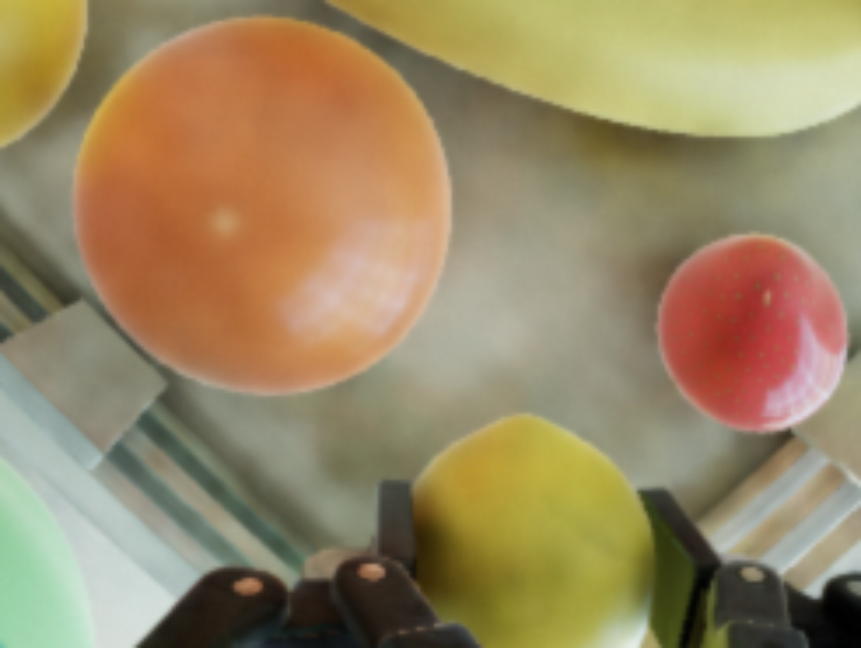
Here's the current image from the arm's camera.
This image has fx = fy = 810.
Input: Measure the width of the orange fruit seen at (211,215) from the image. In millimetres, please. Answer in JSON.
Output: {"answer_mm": 63}
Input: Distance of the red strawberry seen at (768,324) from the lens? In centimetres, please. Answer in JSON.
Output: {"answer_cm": 14.5}
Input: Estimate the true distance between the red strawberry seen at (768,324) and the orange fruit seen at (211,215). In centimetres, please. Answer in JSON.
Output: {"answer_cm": 10.7}
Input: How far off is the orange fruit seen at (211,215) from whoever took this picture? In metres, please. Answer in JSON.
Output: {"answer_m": 0.114}
